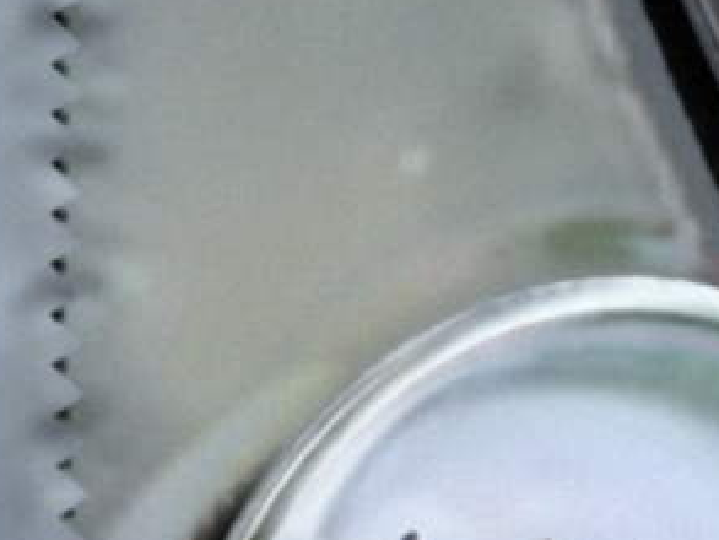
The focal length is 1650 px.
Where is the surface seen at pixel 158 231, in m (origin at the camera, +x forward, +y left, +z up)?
(0.178, 0.022, 0.004)

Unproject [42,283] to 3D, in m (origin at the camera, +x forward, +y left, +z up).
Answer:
(0.166, 0.032, -0.001)

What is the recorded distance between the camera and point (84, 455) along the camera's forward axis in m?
0.172

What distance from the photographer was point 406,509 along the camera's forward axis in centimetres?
17.9

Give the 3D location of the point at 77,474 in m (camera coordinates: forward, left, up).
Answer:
(0.171, 0.029, -0.021)

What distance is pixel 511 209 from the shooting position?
0.641 feet

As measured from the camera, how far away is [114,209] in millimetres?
177

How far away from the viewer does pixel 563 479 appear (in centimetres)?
18.7

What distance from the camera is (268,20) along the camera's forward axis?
0.611 feet

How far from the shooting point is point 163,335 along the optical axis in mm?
177

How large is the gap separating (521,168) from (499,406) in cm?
3.2

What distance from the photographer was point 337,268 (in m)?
0.186

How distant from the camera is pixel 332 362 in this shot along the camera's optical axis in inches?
7.25
